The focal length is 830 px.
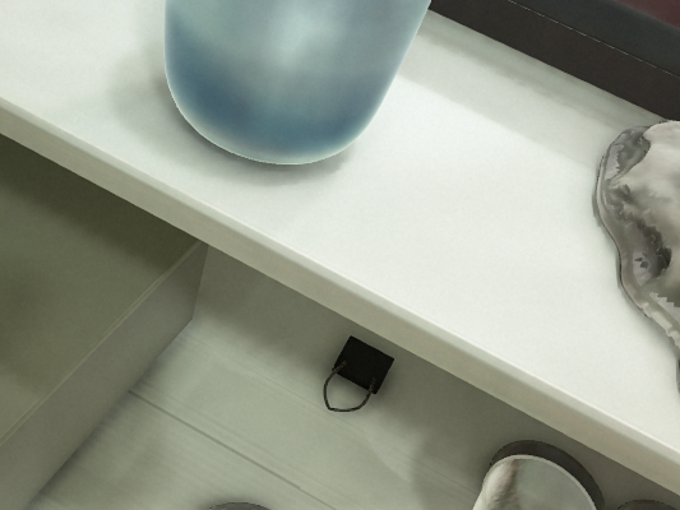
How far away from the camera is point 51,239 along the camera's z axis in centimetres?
49.7

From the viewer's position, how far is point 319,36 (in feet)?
0.879

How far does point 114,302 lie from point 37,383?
0.068 metres

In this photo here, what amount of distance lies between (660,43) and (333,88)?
0.183m

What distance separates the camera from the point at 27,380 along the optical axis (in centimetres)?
42.7

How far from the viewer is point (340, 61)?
0.278 meters

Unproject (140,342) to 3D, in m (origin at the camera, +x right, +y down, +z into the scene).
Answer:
(-0.128, 0.056, 0.531)

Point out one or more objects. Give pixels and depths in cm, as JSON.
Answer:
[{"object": "small black block", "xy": [360, 355], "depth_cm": 62.3}]

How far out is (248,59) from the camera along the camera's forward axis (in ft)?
0.908

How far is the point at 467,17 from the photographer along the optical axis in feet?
1.713

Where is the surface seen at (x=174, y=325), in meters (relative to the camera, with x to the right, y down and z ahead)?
(-0.117, 0.050, 0.580)

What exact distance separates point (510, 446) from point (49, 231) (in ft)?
1.158

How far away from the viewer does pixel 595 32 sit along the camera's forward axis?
394 mm

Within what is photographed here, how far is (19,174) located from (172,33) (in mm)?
276

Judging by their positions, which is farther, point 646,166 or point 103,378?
point 103,378

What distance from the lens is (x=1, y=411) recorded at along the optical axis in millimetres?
411

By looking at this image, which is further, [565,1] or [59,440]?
[59,440]
